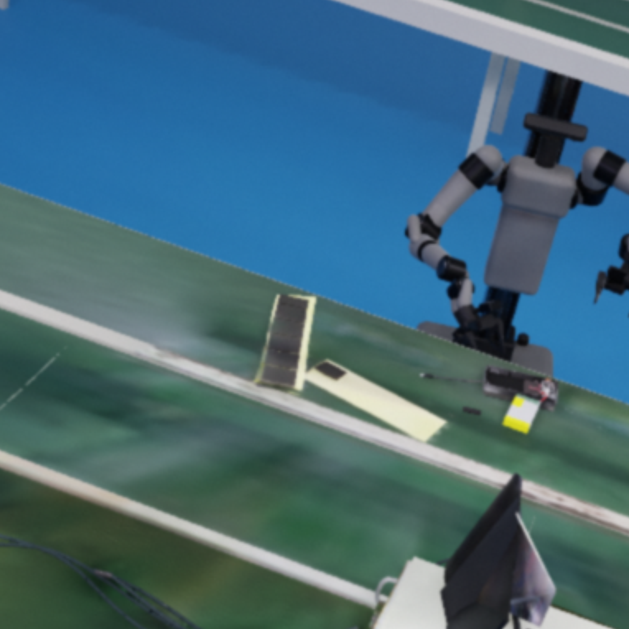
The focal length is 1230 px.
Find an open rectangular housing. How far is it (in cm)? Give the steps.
Location: (511, 382)
Edges: (484, 377), (558, 394)
Span in pixels = √((558 − 484)² + (394 − 377)²) = 76 px
True span ≈ 17.4 cm
Depth = focal length × true span / span in pixels = 1230 × 17.4 / 76 = 281.6 cm
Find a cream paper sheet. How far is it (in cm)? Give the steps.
Location: (336, 374)
Edges: (312, 367), (434, 431)
Span in pixels = √((434 − 312)² + (431 − 367)²) = 138 px
True span ≈ 31.1 cm
Depth = focal length × true span / span in pixels = 1230 × 31.1 / 138 = 277.2 cm
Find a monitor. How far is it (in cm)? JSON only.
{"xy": [493, 552], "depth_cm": 192.3}
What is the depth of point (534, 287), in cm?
368.5
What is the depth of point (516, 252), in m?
3.621
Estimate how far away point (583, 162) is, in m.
3.440
